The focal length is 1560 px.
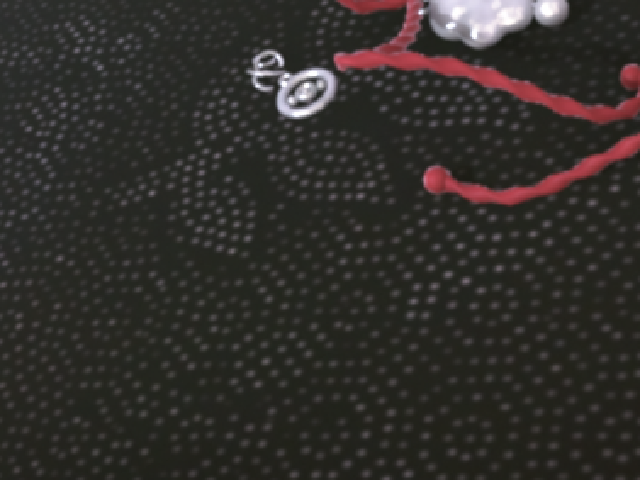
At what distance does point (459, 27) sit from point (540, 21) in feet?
0.05

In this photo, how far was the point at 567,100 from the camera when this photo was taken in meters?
0.25

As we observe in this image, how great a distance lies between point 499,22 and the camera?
28.4 cm

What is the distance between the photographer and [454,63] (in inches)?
9.88

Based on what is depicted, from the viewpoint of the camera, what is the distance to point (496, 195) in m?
0.26

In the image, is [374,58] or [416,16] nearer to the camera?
[374,58]

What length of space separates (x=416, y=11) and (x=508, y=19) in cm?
1.7

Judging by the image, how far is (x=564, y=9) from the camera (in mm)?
280

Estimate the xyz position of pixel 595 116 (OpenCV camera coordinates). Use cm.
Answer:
(4.5, -2.0, 25.3)

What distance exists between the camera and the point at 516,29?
0.28 metres

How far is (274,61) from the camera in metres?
0.31

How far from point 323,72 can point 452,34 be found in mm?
27

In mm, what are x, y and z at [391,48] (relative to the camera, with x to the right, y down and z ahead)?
(12, -33, 267)

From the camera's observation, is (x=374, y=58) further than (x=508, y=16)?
No

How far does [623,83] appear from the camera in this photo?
265mm

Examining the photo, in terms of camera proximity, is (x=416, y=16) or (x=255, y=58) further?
(x=255, y=58)

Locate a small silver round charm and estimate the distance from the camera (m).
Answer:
[301,94], 0.300 m

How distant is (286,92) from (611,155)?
7.4 cm
